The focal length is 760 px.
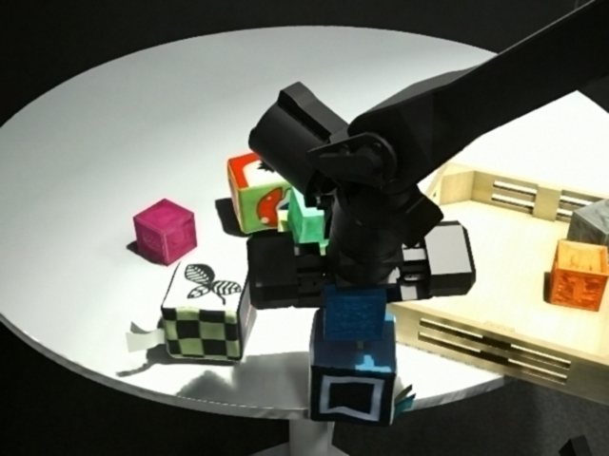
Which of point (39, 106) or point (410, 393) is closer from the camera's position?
point (410, 393)

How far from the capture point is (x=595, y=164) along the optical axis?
3.672 feet

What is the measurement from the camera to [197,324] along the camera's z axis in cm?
77.0

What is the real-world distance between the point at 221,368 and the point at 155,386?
0.228ft

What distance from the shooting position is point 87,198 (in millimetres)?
1065

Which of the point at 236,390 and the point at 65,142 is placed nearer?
the point at 236,390

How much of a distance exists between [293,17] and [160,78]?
0.414 meters

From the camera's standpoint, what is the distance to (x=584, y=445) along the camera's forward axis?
691 millimetres

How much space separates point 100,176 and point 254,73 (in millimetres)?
400

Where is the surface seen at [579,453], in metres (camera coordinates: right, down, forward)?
(0.247, 0.203, 0.687)

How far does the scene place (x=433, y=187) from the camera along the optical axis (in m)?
0.977

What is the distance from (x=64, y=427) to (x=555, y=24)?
5.085 ft

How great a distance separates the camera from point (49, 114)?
126.9 cm

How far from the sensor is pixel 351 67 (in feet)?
4.597

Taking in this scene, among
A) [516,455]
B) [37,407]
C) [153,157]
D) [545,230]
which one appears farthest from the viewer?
[37,407]

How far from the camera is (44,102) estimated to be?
130.5 cm

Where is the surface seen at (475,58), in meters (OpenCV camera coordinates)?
(0.319, -0.317, 1.428)
